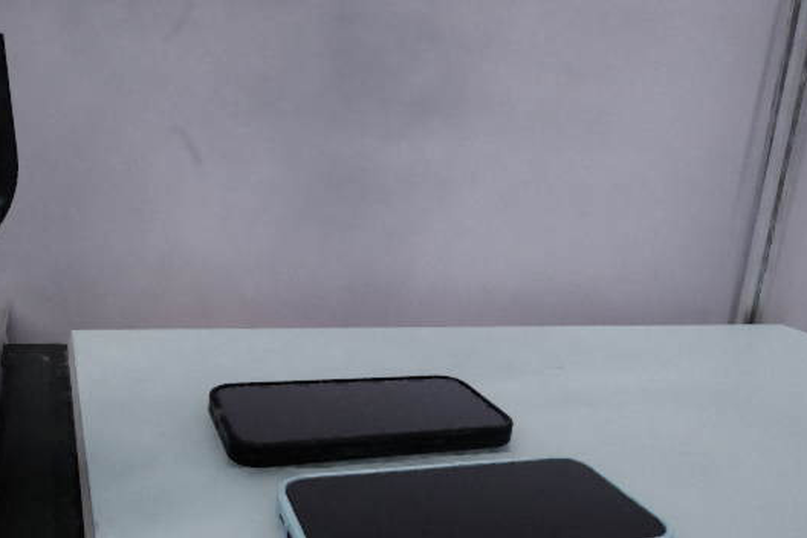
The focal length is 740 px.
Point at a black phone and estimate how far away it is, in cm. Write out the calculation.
Pixel: (327, 404)
Opposite edges: (215, 426), (507, 415)
Span in the image = √((507 - 215)² + (426 - 415)²) = 292 px
True span ≈ 15.5 cm
Depth = focal length · true span / span in the image = 740 · 15.5 / 292 = 39.3 cm
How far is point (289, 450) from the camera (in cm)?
33.4
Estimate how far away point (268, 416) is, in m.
0.36
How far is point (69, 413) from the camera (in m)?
0.41
